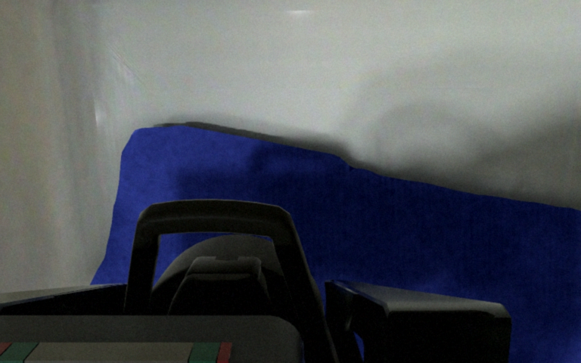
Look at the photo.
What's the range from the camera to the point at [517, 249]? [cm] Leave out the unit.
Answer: 20.5
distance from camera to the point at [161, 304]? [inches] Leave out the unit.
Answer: 5.4
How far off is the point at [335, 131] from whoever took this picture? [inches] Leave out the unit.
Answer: 8.5
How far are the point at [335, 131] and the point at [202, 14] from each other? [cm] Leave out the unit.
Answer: 6.6
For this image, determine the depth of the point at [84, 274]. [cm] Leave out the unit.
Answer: 24.2
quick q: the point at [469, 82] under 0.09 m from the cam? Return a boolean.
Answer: False
